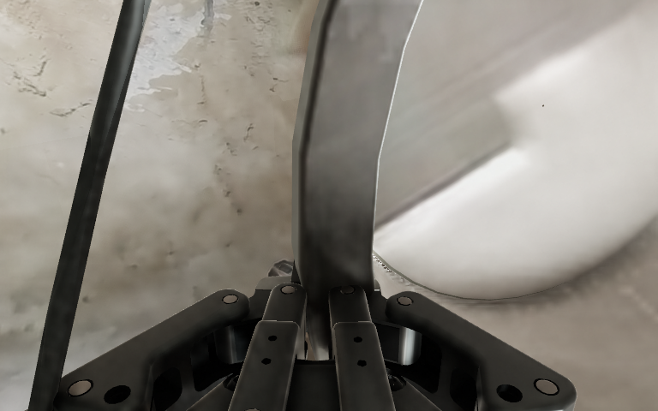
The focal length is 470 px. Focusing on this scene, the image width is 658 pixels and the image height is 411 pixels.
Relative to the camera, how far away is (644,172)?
43.0cm

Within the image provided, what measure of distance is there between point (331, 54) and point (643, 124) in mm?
398

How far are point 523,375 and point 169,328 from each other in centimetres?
9.6

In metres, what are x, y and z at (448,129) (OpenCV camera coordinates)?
(0.095, -0.060, 0.370)

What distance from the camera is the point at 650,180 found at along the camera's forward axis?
43.5cm

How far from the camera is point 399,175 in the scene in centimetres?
37.6

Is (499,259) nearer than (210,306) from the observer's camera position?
No

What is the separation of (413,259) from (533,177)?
0.412 ft

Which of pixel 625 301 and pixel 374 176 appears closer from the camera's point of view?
pixel 374 176

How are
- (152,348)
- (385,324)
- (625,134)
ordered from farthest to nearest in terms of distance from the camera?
(625,134) > (385,324) > (152,348)

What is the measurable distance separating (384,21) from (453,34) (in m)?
0.24

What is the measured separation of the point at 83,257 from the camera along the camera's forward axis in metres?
0.11

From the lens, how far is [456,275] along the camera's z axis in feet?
1.39

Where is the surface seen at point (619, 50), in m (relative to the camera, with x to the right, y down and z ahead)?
(0.235, -0.125, 0.379)

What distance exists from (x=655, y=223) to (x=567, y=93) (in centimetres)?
17.6

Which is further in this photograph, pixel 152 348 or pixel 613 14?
pixel 613 14

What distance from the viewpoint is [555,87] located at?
0.38m

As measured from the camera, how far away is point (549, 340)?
402mm

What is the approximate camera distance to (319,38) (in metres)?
0.13

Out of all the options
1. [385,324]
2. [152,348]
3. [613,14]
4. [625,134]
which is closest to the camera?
[152,348]

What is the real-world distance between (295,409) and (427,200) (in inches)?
11.75

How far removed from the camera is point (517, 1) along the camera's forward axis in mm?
345

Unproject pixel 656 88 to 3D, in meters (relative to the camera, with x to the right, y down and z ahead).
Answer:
(0.281, -0.100, 0.400)
